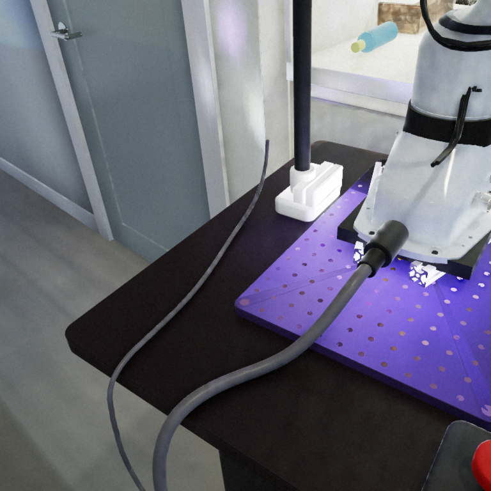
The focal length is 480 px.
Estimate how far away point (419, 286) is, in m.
0.592
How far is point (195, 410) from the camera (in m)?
0.482
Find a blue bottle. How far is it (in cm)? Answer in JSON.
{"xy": [364, 42], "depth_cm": 110.7}
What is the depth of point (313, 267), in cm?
63.3
